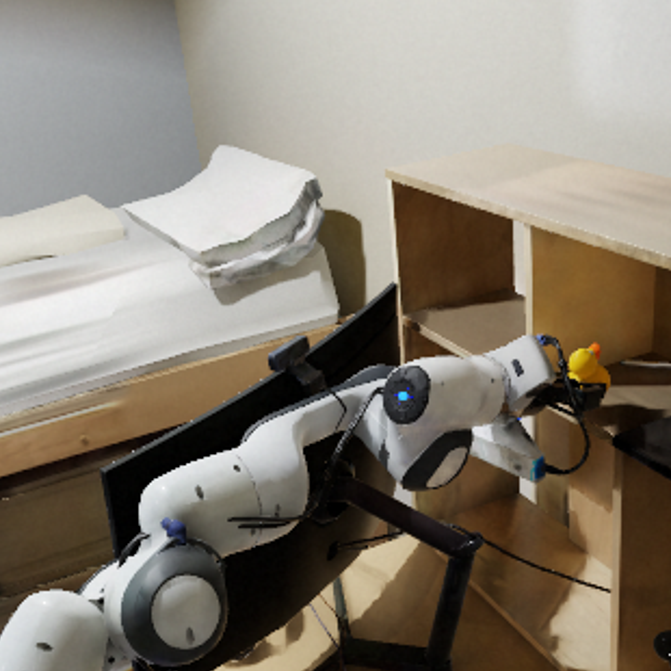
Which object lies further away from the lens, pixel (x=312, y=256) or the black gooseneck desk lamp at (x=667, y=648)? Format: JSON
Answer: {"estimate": "pixel (x=312, y=256)"}
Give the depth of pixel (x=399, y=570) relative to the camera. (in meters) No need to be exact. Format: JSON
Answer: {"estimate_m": 1.8}
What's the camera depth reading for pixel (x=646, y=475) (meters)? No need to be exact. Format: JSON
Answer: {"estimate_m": 1.3}
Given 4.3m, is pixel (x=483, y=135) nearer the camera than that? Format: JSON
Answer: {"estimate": true}
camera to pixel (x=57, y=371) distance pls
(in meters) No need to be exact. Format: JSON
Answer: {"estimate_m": 2.3}
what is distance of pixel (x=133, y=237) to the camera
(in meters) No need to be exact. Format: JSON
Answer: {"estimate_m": 2.7}
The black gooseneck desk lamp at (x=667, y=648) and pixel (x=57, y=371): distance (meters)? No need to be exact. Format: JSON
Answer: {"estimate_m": 1.7}
